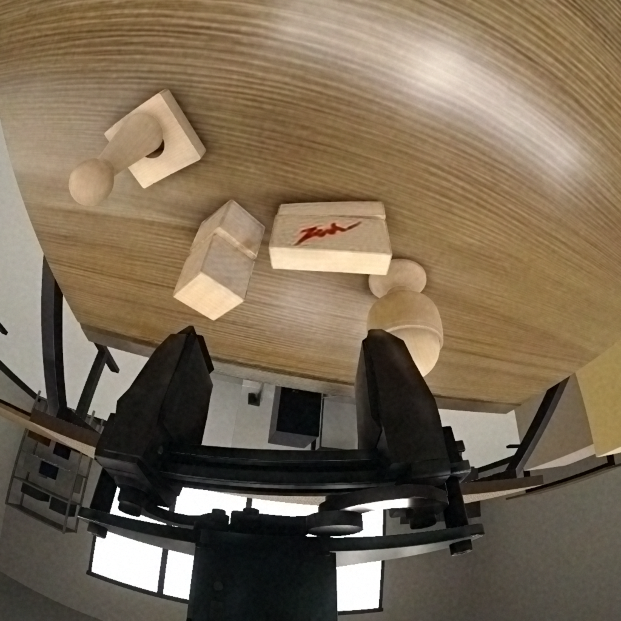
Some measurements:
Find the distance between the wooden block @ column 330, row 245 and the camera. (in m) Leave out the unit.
0.156
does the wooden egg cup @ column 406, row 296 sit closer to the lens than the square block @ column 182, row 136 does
No.
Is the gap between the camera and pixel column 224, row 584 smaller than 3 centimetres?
No.
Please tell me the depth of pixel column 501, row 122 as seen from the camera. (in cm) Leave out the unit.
12.6
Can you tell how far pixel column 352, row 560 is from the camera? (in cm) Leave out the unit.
6.2
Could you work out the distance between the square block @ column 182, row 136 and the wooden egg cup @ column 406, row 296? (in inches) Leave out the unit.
6.1
